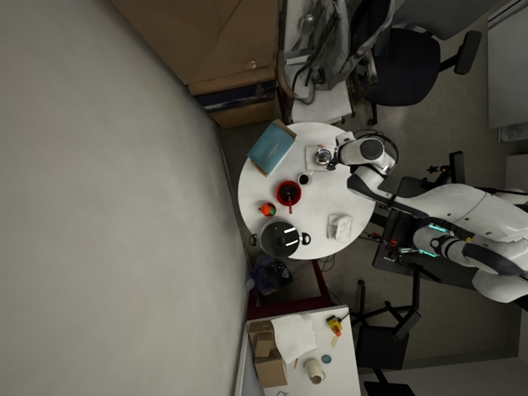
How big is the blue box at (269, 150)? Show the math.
Real span ≈ 26.7 cm
Opposite edges: (256, 168), (287, 127)
Apparent span = √((287 − 256)² + (168 − 127)²) = 51 px
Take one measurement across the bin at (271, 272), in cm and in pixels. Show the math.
Real span ≈ 44.7 cm
Opposite edges: (245, 284), (286, 263)
Apparent span = √((286 − 245)² + (284 − 263)²) = 46 px
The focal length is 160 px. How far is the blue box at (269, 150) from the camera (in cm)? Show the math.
Distance from the camera = focal length × real span ÷ apparent span = 160 × 26.7 ÷ 51 = 83.8 cm
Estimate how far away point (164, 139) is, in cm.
75.5
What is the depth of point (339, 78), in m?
1.022
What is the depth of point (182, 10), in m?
0.545
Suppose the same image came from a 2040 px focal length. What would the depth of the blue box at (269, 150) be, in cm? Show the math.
Distance from the camera = focal length × real span ÷ apparent span = 2040 × 26.7 ÷ 51 = 1068.0 cm
